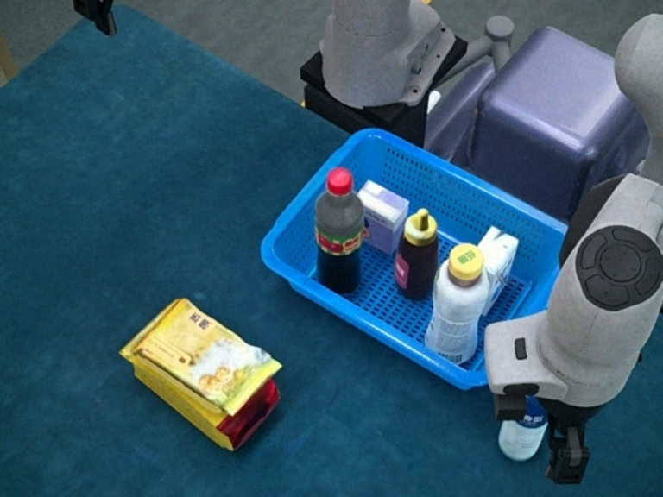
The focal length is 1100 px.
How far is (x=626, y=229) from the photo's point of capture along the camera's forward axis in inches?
34.54

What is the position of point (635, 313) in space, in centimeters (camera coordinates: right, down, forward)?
(23.7, 5.1, 85.8)

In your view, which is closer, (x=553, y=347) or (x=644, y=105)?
(x=553, y=347)

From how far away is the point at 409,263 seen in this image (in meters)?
1.401

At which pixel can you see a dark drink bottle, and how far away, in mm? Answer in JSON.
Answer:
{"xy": [334, 226], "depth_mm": 1329}

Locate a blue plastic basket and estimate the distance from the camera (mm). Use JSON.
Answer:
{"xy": [367, 156], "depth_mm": 1526}

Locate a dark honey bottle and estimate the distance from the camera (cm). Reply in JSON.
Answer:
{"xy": [413, 279], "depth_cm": 142.4}

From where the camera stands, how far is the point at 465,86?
212.7 centimetres

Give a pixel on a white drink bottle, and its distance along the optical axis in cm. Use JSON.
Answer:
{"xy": [448, 329], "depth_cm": 135.3}

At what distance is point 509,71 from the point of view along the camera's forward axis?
1668 millimetres

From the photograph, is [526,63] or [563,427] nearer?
[563,427]

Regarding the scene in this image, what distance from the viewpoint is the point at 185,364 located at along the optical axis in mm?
1310

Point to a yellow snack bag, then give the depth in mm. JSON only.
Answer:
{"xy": [229, 381], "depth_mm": 1300}

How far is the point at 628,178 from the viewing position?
3.126ft

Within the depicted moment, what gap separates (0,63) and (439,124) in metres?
0.836

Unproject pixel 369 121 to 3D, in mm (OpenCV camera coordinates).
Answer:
(56, -192, 1656)

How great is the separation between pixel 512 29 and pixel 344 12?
55.0cm

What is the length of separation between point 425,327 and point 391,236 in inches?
5.09

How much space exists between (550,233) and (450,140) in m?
0.669

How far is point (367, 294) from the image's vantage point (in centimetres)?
148.6

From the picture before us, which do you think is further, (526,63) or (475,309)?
(526,63)

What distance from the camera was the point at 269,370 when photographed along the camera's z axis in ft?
4.353
